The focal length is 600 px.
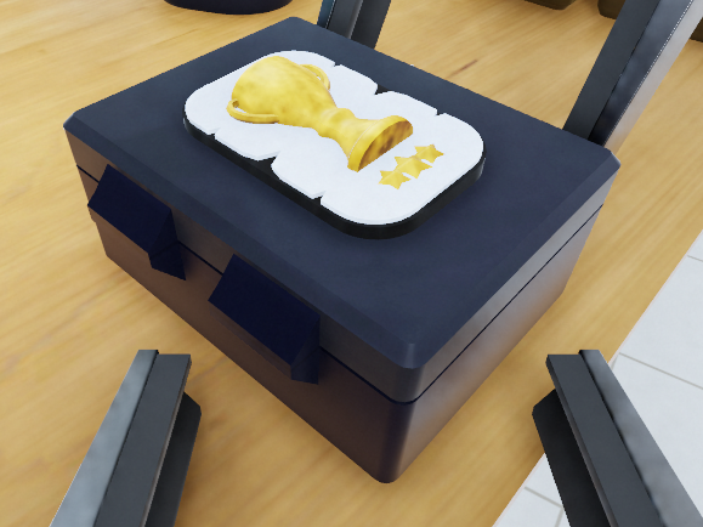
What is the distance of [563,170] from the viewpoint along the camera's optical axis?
0.149m

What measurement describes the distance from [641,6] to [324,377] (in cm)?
12.1

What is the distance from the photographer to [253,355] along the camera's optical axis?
0.155 metres

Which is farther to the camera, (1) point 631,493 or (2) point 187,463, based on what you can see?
(2) point 187,463

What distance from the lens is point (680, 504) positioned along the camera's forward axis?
106 mm

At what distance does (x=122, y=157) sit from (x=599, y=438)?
0.412 feet

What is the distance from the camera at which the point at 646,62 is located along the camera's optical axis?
15.4 centimetres

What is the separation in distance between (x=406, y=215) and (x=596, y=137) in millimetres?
68

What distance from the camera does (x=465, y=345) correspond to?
12.8 cm

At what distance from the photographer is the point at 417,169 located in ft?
0.452

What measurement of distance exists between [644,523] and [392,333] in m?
0.054

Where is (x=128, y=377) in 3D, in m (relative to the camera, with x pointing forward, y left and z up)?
(0.130, 0.048, -0.025)

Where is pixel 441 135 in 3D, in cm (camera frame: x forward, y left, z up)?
(14.8, -2.2, 3.1)

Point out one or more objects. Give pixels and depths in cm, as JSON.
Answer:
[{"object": "black trophy box", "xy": [289, 171], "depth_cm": 13.8}]

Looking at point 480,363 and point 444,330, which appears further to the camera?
point 480,363

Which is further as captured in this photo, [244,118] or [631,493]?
[244,118]

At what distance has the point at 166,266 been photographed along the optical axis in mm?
151

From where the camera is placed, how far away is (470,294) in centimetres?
12.0
